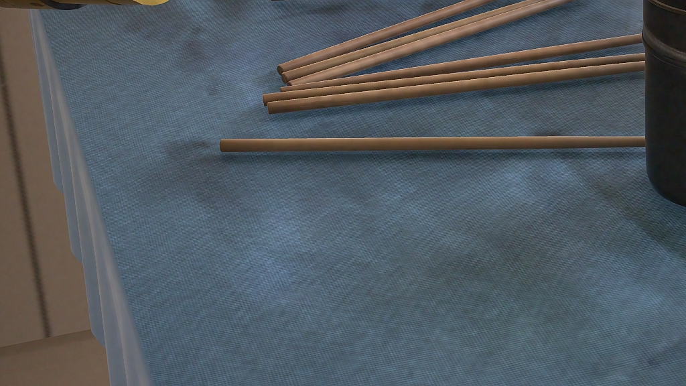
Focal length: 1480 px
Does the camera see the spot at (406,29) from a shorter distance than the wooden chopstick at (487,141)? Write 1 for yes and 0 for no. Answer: 0
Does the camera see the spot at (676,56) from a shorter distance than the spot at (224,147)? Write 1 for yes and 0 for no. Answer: 1
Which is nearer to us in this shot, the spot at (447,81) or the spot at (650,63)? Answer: The spot at (650,63), it seems.
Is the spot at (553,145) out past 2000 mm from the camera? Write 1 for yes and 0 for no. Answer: 0
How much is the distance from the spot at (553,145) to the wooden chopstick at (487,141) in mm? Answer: Roughly 34 mm in a straight line.
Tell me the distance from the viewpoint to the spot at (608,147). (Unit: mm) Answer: 764 mm.
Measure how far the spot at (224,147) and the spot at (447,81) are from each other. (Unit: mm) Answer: Just about 141 mm.
